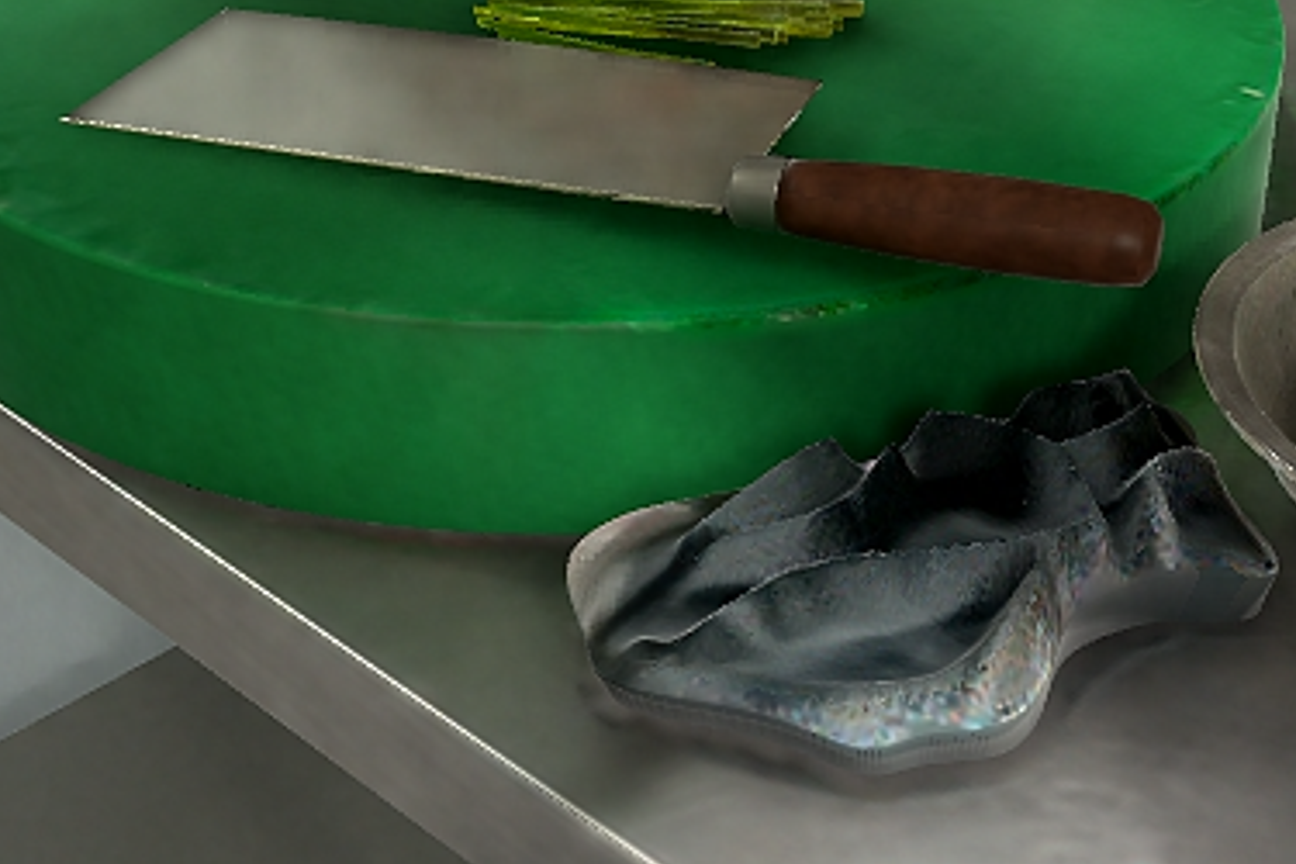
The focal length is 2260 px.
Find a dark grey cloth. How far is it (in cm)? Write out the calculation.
Position in the image: (876, 651)
Edge pixels: (625, 704), (1222, 480)
Size in the image = √((1222 - 625)² + (704 - 480)²) = 638 px
True size ≈ 16.5 cm
Depth = focal length · true size / size in the image = 2260 · 16.5 / 638 = 58.4 cm
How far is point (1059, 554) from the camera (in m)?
0.556
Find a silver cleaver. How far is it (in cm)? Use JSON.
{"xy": [1093, 240], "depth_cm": 57.4}
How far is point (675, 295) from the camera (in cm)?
58.2
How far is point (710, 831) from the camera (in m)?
0.509
